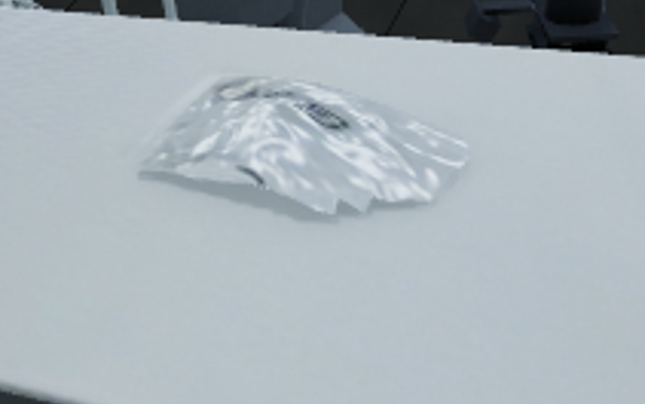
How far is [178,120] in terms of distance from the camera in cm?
45.1

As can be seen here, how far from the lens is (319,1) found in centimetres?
182.7

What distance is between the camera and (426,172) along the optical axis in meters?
0.405

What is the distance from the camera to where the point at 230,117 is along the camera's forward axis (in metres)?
0.436

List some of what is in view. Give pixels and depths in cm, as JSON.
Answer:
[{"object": "small clear hardware bag", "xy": [307, 139], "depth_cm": 41.3}]

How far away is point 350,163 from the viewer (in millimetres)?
403
